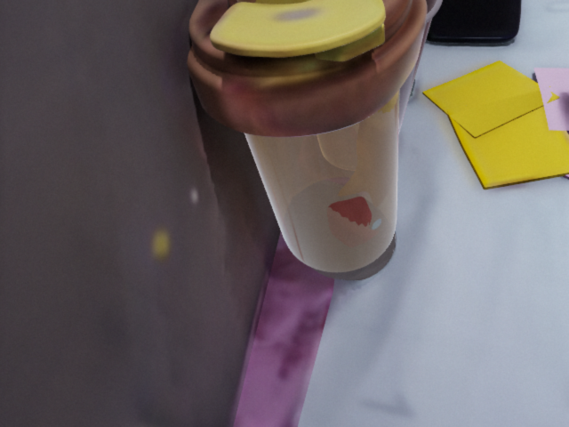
Distance from camera to the yellow paper sheets at x=498, y=115: does it exceed 20 centimeters?

Yes.

Let me check the distance from the spot at x=458, y=255 to the yellow paper sheets at x=498, y=115. Answer in centimeters.

12.7

At what distance from the camera does the spot at x=156, y=157 appear, in centimeters?

15.6

Calculate the distance from the spot at x=167, y=260 to the spot at x=156, y=157. Answer in centimeters.

4.1

what depth is the spot at x=271, y=276 at
Answer in centimeters.

30.1

Depth to the spot at x=167, y=260, please. Answer in centimeters.

16.8

distance camera the spot at x=427, y=381
Answer in centimeters.

24.4

Find the real distance, not the image one, between the spot at x=427, y=381 and the spot at x=308, y=413. Answer in centimeters.

7.1

